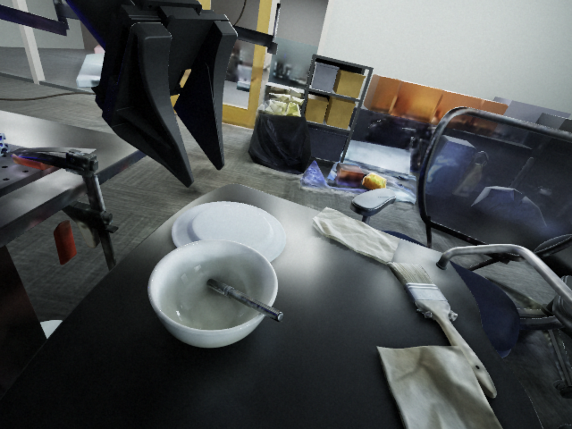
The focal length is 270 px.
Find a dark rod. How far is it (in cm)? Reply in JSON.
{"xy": [277, 315], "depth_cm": 23.5}
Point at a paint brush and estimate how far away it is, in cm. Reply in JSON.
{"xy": [422, 282], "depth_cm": 42.6}
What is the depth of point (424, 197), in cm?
104.0
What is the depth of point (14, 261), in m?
1.140
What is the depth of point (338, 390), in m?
0.275
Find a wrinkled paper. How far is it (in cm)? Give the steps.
Pixel: (349, 234)
Endpoints: (314, 217), (394, 252)
Size in pixels = sqrt((394 - 314)^2 + (252 - 217)^2) = 87 px
Actual size: about 16.5 cm
Depth = focal length * actual size / size in pixels = 270 * 16.5 / 87 = 51.2 cm
